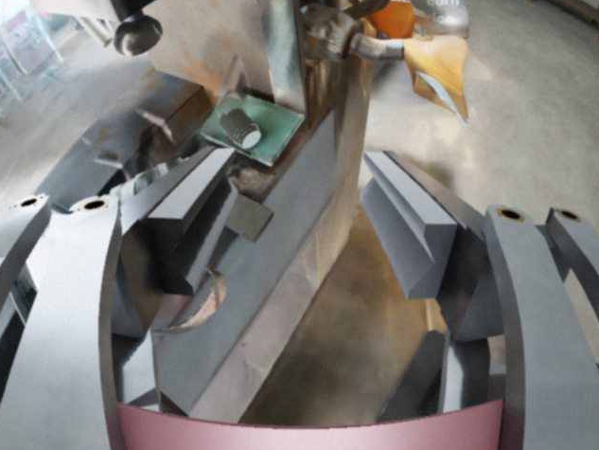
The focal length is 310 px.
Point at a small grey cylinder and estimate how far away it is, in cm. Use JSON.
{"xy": [245, 128], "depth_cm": 34.1}
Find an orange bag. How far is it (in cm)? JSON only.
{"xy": [433, 63], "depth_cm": 43.7}
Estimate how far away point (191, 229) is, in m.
0.076
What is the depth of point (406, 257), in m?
0.072
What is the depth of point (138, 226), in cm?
5.4
